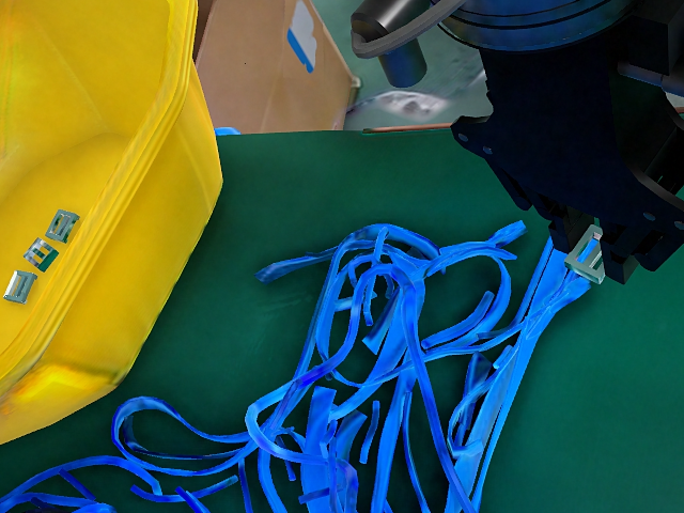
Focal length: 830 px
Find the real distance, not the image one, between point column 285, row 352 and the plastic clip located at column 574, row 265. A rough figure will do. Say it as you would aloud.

seven inches

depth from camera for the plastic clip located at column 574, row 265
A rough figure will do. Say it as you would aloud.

thirteen inches

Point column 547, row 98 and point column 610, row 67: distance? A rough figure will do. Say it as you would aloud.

one inch

